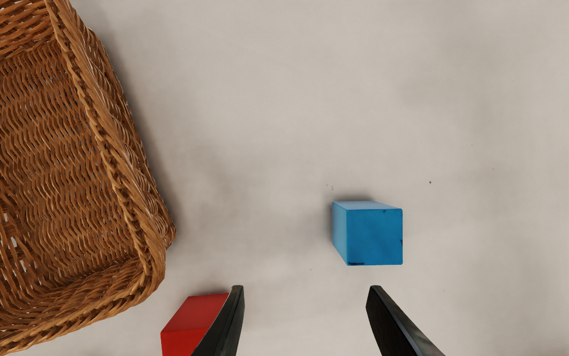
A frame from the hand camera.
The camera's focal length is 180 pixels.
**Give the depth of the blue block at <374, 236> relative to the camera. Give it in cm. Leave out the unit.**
16.2

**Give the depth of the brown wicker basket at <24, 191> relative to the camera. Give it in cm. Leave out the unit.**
18.9

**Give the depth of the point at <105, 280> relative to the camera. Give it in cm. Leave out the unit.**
17.6

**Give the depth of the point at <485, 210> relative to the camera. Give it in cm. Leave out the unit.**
21.3

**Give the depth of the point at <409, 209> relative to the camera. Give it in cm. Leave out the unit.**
21.2

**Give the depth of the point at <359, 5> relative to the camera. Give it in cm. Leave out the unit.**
20.7

